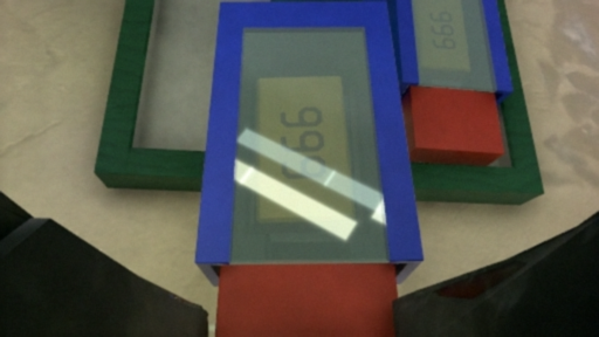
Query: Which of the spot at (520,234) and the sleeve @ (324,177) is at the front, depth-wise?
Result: the sleeve @ (324,177)
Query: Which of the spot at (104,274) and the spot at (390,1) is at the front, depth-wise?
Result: the spot at (104,274)
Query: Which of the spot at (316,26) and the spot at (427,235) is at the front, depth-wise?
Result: the spot at (316,26)
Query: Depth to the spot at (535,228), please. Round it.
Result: 7 inches
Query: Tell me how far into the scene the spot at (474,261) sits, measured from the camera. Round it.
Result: 7 inches
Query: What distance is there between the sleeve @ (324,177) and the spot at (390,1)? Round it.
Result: 5 inches
